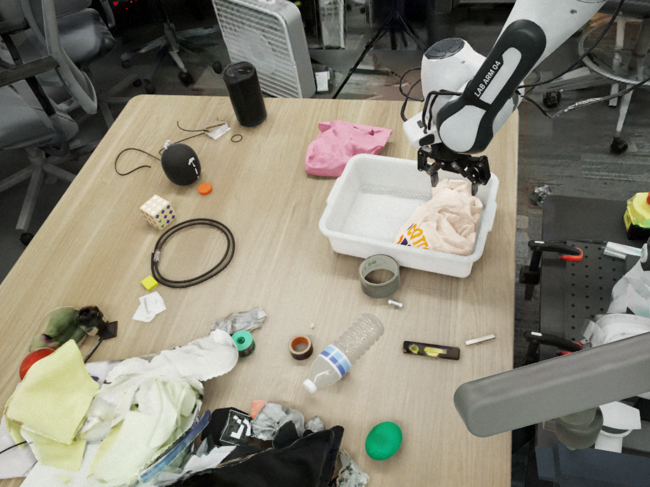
Which of the pink cloth at 339,134 and the surface at 305,334 is at the front, depth-wise?
=> the surface at 305,334
Taking the surface at 174,323 as the reference, how far behind it is the chair at 26,104 in depth?
=> 1.07 metres
Compute the depth difference, the surface at 94,49 minus the surface at 174,342.
=> 1.29 metres
Measure the chair at 26,104 to the surface at 305,334, straight line.
=> 1.81 metres
